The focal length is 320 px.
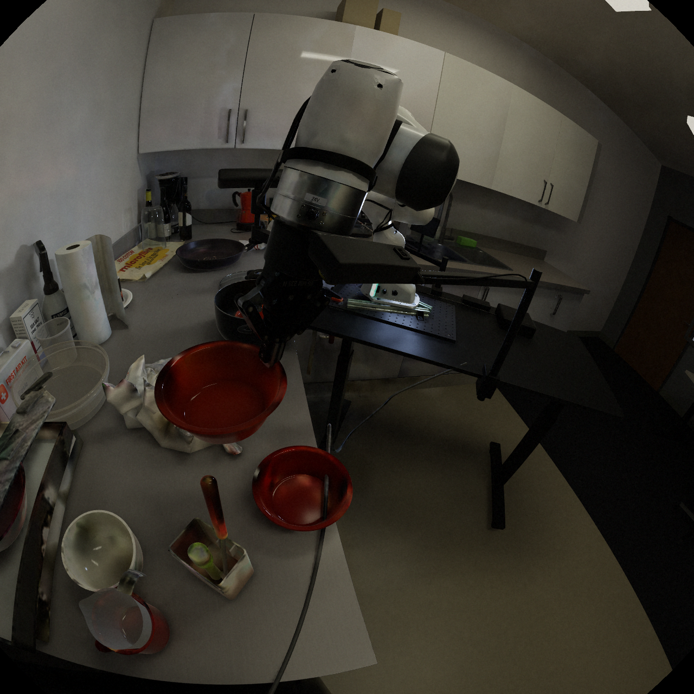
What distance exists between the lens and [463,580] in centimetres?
110.4

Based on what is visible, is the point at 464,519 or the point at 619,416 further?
the point at 464,519

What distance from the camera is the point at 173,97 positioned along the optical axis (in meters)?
1.07

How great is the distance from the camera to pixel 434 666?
2.506ft

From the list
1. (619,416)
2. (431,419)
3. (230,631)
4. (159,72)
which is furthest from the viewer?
(431,419)

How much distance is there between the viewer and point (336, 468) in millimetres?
496

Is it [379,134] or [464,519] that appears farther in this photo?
[464,519]

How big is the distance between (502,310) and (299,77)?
151.1 centimetres

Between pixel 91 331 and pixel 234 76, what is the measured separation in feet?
4.53

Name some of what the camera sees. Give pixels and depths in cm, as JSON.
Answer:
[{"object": "marbled flat slab", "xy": [26, 423], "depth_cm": 34.7}, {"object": "dark frying pan", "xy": [192, 252], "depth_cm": 130.1}, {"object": "red bowl", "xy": [230, 395], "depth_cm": 39.0}, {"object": "white paper towel roll", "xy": [83, 261], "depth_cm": 58.0}, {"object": "cabinet door", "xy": [192, 113], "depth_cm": 115.4}]

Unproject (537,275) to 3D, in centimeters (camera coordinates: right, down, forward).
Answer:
(47.7, -17.8, 67.9)

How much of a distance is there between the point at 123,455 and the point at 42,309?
536mm

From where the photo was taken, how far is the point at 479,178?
173.0 centimetres

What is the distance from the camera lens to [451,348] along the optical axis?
998 millimetres

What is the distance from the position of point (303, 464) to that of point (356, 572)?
0.98 meters

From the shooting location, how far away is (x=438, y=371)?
2214mm

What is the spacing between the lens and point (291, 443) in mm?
581

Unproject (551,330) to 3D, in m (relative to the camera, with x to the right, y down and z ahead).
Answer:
(0.965, -0.078, 1.280)
